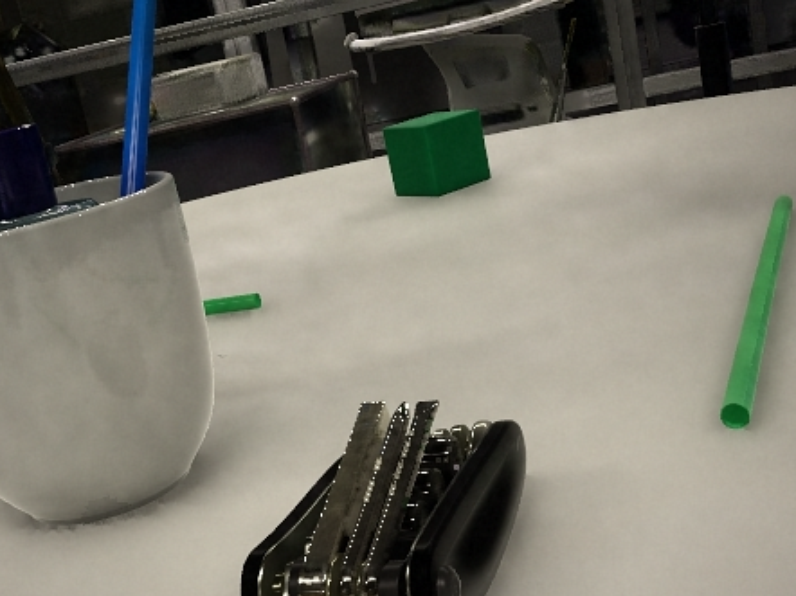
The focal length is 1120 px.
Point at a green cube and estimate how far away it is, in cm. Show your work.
Pixel: (458, 146)
Opposite edges: (389, 163), (484, 144)
Span in pixels = sqrt((484 - 389)^2 + (163 - 144)^2) = 97 px
Real span: about 6.7 cm
Distance = focal length * real span / span in pixels = 1120 * 6.7 / 97 = 77.4 cm
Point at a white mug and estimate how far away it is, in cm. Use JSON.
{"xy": [123, 355], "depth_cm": 32.7}
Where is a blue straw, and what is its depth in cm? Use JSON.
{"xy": [143, 90], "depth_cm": 37.8}
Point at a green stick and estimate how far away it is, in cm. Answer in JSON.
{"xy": [768, 272], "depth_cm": 41.7}
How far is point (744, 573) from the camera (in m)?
0.245
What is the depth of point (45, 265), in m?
0.313
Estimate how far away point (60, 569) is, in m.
0.325
